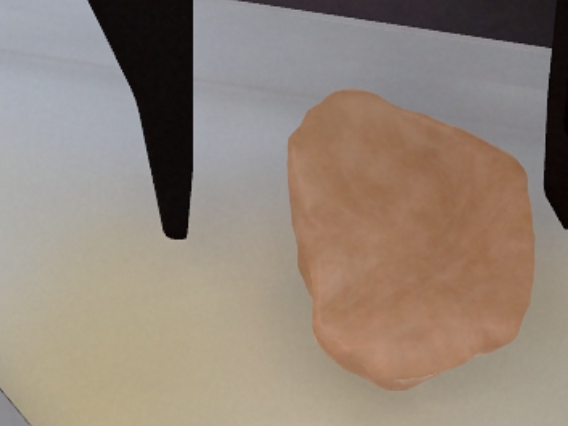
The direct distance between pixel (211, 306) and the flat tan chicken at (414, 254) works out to 1.4 inches.
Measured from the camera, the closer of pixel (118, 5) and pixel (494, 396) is pixel (118, 5).
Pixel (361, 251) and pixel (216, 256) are 1.1 inches apart.
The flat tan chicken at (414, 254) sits 9.1 inches from the camera.
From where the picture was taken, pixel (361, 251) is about 9.0 inches away.
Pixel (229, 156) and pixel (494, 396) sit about 2.4 inches from each other.
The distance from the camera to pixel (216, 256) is 9.5 inches.
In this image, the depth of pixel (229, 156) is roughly 9.9 inches.
